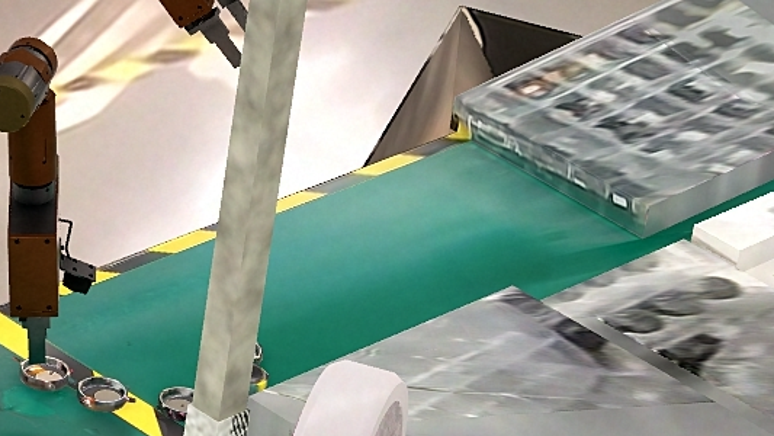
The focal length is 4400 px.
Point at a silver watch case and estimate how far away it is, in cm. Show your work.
Pixel: (57, 368)
Edge pixels: (19, 373), (72, 373)
Apparent span = 72 - 19 = 53 px
Actual span ≈ 5.0 cm
Depth = focal length · actual span / apparent span = 4400 · 5.0 / 53 = 415.1 cm
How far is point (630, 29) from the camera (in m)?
4.840
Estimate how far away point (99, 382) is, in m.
4.097
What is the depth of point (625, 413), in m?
4.061
